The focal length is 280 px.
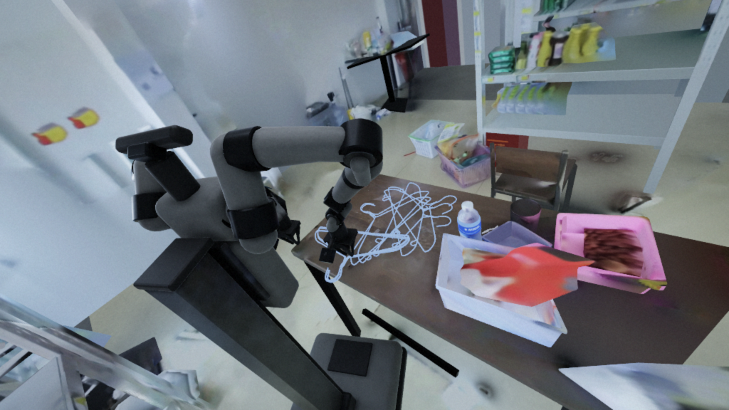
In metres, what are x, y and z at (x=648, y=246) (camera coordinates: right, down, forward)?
(0.748, 0.110, 0.744)

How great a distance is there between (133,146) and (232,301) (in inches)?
15.08

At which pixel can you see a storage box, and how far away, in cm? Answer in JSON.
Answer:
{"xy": [504, 280], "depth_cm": 71.7}

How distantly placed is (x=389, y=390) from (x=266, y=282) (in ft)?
2.775

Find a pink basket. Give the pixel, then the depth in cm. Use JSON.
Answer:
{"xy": [619, 258], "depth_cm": 76.6}

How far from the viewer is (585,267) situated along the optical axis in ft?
2.428

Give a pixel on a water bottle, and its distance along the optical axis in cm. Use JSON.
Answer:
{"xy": [471, 223], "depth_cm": 83.6}

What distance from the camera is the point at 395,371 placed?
4.191ft

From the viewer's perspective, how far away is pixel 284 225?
101.9 centimetres

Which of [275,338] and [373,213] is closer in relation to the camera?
[275,338]

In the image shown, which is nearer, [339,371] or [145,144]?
[145,144]

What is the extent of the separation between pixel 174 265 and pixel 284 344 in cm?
41.6

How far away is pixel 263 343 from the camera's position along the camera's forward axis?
752mm

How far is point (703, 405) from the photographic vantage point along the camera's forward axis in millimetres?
530

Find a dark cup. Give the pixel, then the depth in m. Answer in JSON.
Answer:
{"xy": [529, 218], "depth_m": 0.887}

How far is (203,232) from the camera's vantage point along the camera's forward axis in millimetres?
647

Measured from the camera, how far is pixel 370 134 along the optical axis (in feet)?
1.669

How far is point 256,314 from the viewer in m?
0.734

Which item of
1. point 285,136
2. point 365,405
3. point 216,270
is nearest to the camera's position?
point 285,136

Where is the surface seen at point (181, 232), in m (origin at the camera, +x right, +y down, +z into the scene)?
(-0.435, 0.065, 0.670)

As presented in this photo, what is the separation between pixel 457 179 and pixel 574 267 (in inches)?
72.90
